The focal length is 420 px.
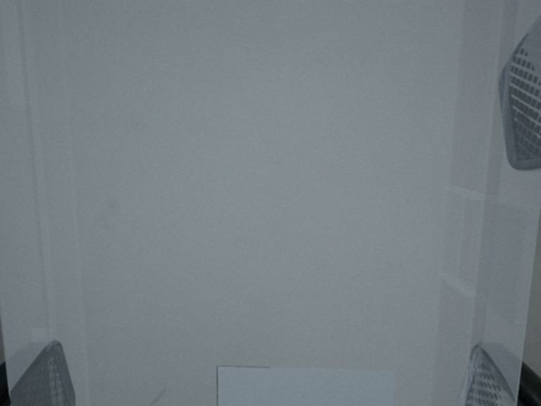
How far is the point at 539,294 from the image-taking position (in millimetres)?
159

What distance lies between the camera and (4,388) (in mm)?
76

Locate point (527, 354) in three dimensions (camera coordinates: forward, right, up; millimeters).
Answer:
(163, 99, -58)

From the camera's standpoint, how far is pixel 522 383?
0.077m

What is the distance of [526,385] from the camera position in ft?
0.251

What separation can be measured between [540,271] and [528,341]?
0.028 m

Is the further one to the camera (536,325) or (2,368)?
(536,325)

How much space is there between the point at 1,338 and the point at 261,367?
133 millimetres

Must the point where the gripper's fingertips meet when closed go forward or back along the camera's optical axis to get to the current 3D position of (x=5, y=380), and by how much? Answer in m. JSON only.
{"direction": "back", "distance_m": 0.017}

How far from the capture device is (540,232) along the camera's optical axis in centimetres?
15.6

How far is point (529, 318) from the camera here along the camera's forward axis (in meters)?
0.160

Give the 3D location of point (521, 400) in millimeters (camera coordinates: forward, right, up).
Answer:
(74, 44, -35)

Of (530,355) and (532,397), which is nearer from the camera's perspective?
(532,397)

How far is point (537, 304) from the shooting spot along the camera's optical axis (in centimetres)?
16.0

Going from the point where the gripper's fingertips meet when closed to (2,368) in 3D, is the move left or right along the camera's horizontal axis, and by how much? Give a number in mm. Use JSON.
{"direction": "left", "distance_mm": 50}

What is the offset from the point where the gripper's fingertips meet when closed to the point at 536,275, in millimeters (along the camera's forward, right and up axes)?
(63, 101, 11)

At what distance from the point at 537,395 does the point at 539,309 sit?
10.2cm

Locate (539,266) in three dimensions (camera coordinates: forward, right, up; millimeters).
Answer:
(157, 100, -24)

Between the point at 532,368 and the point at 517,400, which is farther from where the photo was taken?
the point at 532,368

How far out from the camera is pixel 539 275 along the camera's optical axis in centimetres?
15.8

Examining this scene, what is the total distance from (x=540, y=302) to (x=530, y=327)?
10 millimetres

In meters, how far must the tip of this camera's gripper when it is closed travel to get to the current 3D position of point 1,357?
0.121

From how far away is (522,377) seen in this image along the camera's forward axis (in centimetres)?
7.9
